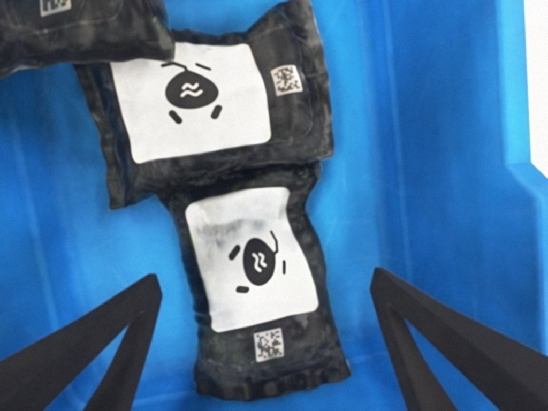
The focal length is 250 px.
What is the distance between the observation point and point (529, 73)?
163 millimetres

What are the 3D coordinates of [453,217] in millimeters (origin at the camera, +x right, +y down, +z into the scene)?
(82, 5, 114)

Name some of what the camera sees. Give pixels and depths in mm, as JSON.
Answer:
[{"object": "black packet", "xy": [266, 321], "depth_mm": 123}]

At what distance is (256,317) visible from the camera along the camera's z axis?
0.400 feet

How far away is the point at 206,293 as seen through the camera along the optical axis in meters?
0.117

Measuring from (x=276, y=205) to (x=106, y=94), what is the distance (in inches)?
3.82

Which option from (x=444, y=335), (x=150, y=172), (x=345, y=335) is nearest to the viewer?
(x=444, y=335)

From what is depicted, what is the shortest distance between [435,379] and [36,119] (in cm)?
21.1

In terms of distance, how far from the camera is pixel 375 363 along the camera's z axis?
0.467 ft

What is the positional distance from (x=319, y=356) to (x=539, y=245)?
0.105 meters

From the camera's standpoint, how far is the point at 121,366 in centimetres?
8.6

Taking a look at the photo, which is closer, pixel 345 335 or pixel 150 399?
pixel 150 399

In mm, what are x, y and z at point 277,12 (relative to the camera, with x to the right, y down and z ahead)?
(2, -91, 118)

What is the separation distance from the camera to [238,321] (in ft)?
0.398

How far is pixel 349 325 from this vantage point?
160 millimetres

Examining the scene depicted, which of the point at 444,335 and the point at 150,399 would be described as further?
the point at 150,399

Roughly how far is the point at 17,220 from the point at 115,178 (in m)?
0.046

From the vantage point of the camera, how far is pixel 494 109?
0.094 metres
